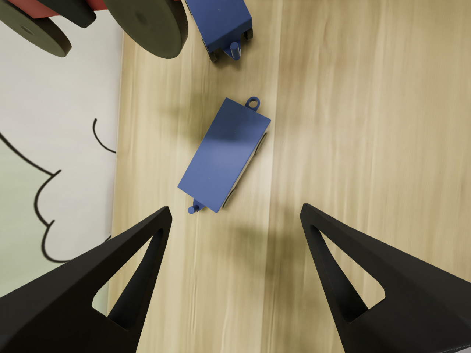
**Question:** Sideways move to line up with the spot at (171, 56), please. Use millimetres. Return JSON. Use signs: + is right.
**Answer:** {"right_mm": -34}

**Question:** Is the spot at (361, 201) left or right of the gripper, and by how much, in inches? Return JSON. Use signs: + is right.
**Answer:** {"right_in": 7.3}

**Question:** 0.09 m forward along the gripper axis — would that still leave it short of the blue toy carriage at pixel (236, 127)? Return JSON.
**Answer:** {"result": true}

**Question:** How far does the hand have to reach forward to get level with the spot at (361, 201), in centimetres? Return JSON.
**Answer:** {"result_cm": 7.7}

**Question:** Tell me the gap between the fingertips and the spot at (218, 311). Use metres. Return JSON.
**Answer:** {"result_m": 0.251}

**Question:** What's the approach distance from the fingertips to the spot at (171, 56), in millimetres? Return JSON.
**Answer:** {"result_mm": 21}

